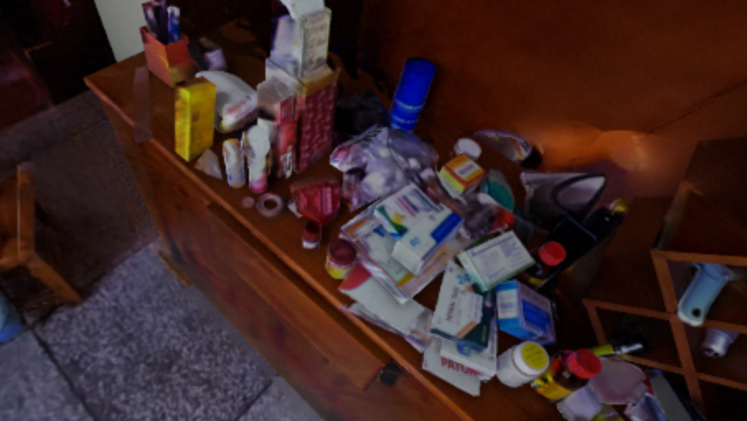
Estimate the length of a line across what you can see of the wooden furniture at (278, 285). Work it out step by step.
Actual size ≈ 37.7 cm
Endpoints: (209, 224), (378, 374)
Apparent size = sqrt((378 - 209)^2 + (374 - 224)^2) = 226 px
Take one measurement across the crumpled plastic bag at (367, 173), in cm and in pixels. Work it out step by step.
Actual size ≈ 10.4 cm
Endpoints: (353, 138), (378, 198)
Apparent size = sqrt((378 - 353)^2 + (198 - 138)^2) = 65 px
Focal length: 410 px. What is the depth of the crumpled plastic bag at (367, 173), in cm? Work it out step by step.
Depth = focal length * actual size / apparent size = 410 * 10.4 / 65 = 65.6 cm
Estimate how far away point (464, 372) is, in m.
0.53
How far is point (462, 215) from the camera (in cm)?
61.4
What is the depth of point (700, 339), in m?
0.51
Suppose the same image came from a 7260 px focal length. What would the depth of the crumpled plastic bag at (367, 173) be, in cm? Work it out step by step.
Depth = focal length * actual size / apparent size = 7260 * 10.4 / 65 = 1161.6 cm
